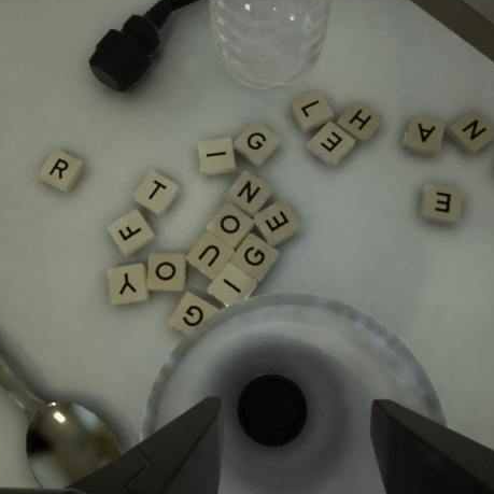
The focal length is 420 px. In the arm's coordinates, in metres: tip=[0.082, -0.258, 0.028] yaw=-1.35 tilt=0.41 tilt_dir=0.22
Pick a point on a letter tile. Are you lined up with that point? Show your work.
Letter tile: at (171, 267)
Spot straight below the gripper: (278, 398)
Error right in the picture: about -0.055 m
Error up in the picture: about 0.066 m
Picture right, in the arm's axes = (cos(yaw), sin(yaw)) = (cos(-1.35), sin(-1.35)) = (0.219, -0.976)
Picture up, in the arm's axes = (-sin(yaw), cos(yaw)) = (0.976, 0.219)
Move = error right * picture right + error up * picture up = -0.055 * (0.219, -0.976) + 0.066 * (0.976, 0.219) = (0.052, 0.068) m
Goal = tip + move = (0.082, -0.258) + (0.052, 0.068) = (0.134, -0.190) m
Distance to move = sqrt(0.052^2 + 0.068^2) = 0.086 m
Lined up (within 0.02 m)? 0.086 >= 0.02, so no
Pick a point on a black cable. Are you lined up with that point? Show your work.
Black cable: at (126, 60)
Spot straight below the gripper: (278, 398)
Error right in the picture: about -0.084 m
Error up in the picture: about 0.179 m
Picture right, in the arm's axes = (cos(yaw), sin(yaw)) = (cos(-1.35), sin(-1.35)) = (0.219, -0.976)
Picture up, in the arm's axes = (-sin(yaw), cos(yaw)) = (0.976, 0.219)
Move = error right * picture right + error up * picture up = -0.084 * (0.219, -0.976) + 0.179 * (0.976, 0.219) = (0.156, 0.121) m
Goal = tip + move = (0.082, -0.258) + (0.156, 0.121) = (0.238, -0.137) m
Distance to move = sqrt(0.156^2 + 0.121^2) = 0.197 m
Lined up (within 0.02 m)? 0.197 >= 0.02, so no
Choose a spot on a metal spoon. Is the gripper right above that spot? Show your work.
Metal spoon: at (52, 452)
Spot straight below the gripper: (278, 398)
Error right in the picture: about -0.109 m
Error up in the picture: about -0.027 m
Picture right, in the arm's axes = (cos(yaw), sin(yaw)) = (cos(-1.35), sin(-1.35)) = (0.219, -0.976)
Picture up, in the arm's axes = (-sin(yaw), cos(yaw)) = (0.976, 0.219)
Move = error right * picture right + error up * picture up = -0.109 * (0.219, -0.976) + (-0.027) * (0.976, 0.219) = (-0.050, 0.100) m
Goal = tip + move = (0.082, -0.258) + (-0.050, 0.100) = (0.032, -0.158) m
Distance to move = sqrt((-0.050)^2 + 0.100^2) = 0.112 m
Lined up (within 0.02 m)? 0.112 >= 0.02, so no
